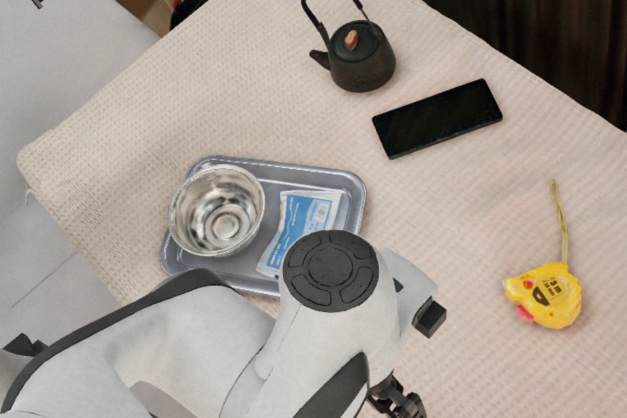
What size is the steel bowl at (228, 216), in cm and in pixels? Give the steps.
True size: about 13.4 cm
Edges: (167, 210), (264, 210)
Size in pixels = 264 - 167 = 97 px
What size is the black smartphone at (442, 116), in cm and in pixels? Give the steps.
True size: about 16.0 cm
Edges: (379, 139), (494, 98)
Size in pixels = sqrt((494 - 379)^2 + (139 - 98)^2) = 122 px
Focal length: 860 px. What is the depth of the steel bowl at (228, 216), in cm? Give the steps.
Depth = focal length * true size / size in pixels = 860 * 13.4 / 97 = 118.8 cm
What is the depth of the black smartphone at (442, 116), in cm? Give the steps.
Depth = focal length * true size / size in pixels = 860 * 16.0 / 122 = 112.8 cm
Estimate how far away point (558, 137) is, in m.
1.101
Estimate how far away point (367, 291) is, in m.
0.603
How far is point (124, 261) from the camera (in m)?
1.202
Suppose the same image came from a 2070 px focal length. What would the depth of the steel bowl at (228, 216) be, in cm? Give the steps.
Depth = focal length * true size / size in pixels = 2070 * 13.4 / 97 = 286.0 cm
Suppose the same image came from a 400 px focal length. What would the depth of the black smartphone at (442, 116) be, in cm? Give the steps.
Depth = focal length * true size / size in pixels = 400 * 16.0 / 122 = 52.5 cm
